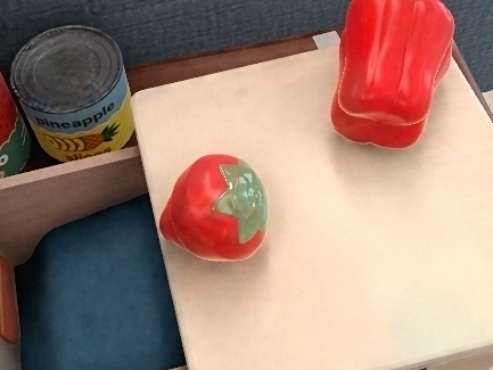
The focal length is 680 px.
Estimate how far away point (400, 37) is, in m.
0.26
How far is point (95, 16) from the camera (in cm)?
41.0
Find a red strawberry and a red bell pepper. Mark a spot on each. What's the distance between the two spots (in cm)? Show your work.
Red strawberry: at (231, 208), depth ≈ 23.2 cm
Red bell pepper: at (395, 56), depth ≈ 25.6 cm
Difference in the image plane ≈ 8.6 cm
Depth difference = 25.6 − 23.2 = 2.4 cm
Straight-line distance = √(difference in the image plane² + depth difference²) = √(8.6² + 2.4²) = 8.9 cm
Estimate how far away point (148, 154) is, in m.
0.29
